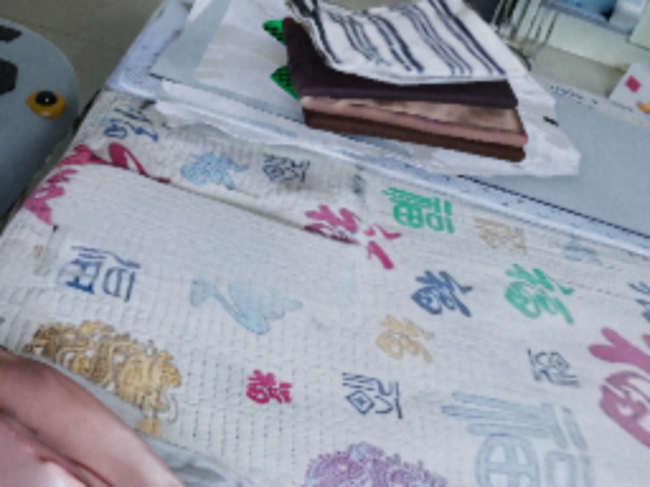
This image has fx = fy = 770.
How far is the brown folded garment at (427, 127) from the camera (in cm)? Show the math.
Physical size ~ 32.0 cm
Endpoints: (305, 117), (527, 137)
Apparent size = sqrt((527 - 305)**2 + (137 - 117)**2) = 223 px
Distance = focal length * physical size / apparent size = 770 * 32.0 / 223 = 110.5 cm
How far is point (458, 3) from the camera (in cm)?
124.7
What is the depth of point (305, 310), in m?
0.79
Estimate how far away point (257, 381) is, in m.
0.69
